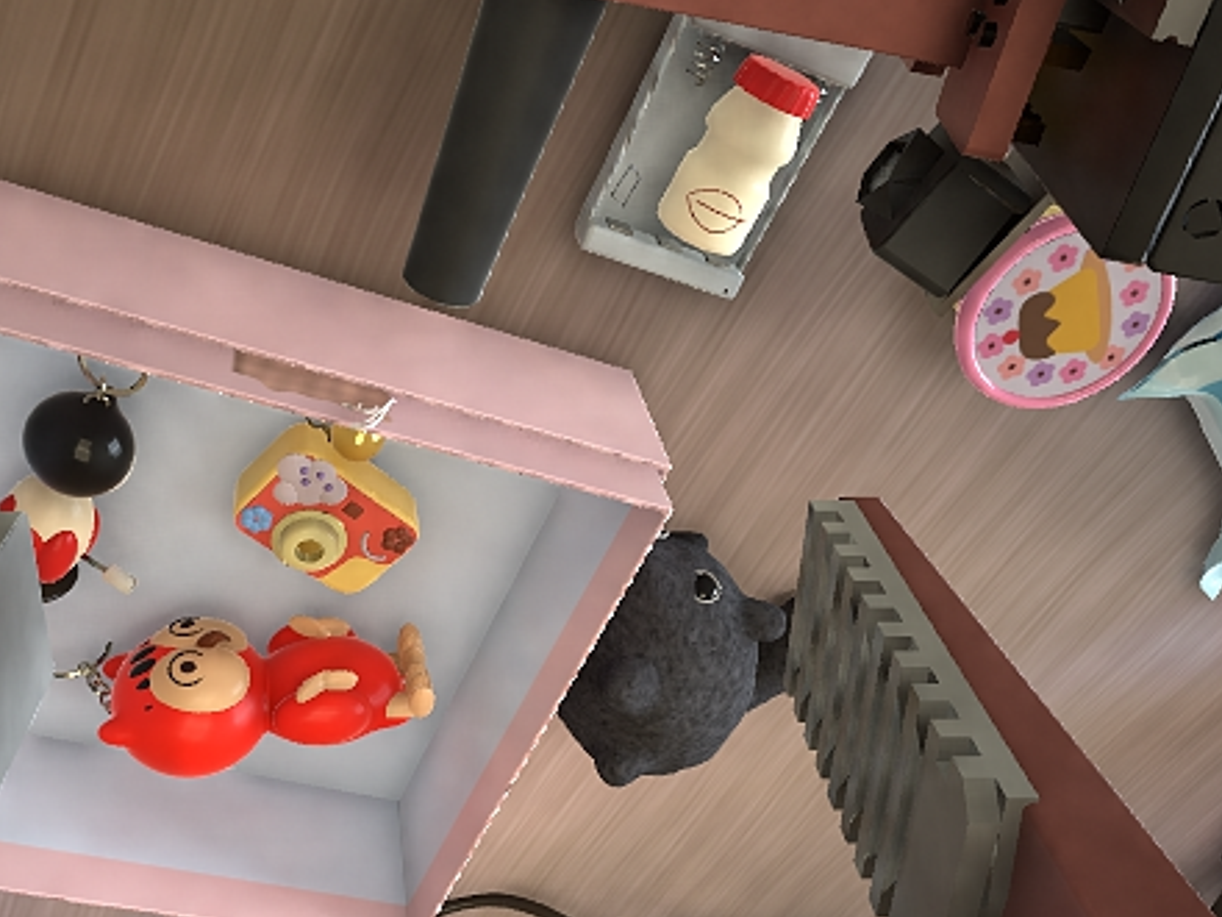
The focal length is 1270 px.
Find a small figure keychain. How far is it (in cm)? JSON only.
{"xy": [56, 443], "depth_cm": 33.7}
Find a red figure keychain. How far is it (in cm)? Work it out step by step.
Pixel: (181, 690)
Edge pixels: (111, 716), (421, 643)
Span in pixels = sqrt((421 - 111)^2 + (716 - 643)^2) = 318 px
Actual span ≈ 9.8 cm
Distance = focal length * actual span / span in pixels = 1270 * 9.8 / 318 = 39.1 cm
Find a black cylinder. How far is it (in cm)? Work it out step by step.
Pixel: (520, 51)
Edge pixels: (450, 107), (549, 136)
Span in pixels = sqrt((549 - 450)^2 + (136 - 107)^2) = 103 px
Actual span ≈ 1.9 cm
Distance = focal length * actual span / span in pixels = 1270 * 1.9 / 103 = 23.4 cm
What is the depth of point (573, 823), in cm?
49.5
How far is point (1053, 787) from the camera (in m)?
0.079
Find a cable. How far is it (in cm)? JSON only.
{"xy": [520, 904], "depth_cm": 50.9}
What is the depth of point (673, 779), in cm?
48.6
